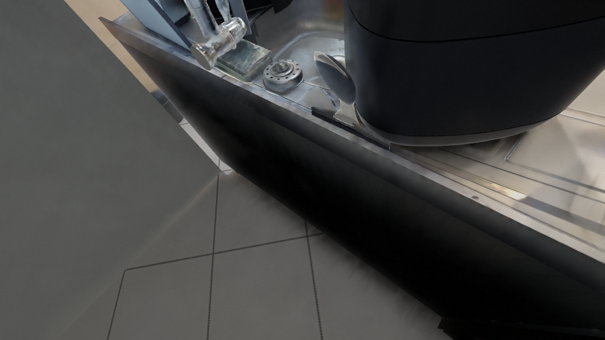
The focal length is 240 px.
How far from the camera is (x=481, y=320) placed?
1.819 feet

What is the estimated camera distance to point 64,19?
636 millimetres

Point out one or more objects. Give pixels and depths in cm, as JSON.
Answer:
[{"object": "steel sink strainer", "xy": [281, 75], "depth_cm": 43.8}, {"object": "silver tap", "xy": [220, 45], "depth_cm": 35.2}, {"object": "chrome tap", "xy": [237, 26], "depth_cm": 35.8}]

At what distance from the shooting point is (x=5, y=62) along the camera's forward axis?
594 millimetres

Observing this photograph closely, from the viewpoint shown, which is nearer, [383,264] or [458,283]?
[458,283]

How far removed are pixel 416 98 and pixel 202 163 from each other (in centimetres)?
119.7

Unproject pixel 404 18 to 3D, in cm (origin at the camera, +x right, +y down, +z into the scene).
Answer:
(8.3, -12.4, 19.5)

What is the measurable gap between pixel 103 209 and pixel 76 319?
0.602m

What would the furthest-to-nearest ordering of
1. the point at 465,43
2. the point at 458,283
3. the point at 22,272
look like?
the point at 22,272 → the point at 458,283 → the point at 465,43

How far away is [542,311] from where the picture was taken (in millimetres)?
345

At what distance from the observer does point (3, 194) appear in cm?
70.7

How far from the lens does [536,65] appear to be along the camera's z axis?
0.209m

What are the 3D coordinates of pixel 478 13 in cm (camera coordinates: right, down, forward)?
(13.2, -11.7, 17.7)

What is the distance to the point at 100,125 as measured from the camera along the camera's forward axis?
0.817 meters

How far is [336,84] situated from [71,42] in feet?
2.797

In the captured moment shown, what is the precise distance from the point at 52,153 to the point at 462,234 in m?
1.102

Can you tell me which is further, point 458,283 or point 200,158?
point 200,158

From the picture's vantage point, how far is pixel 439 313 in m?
0.771
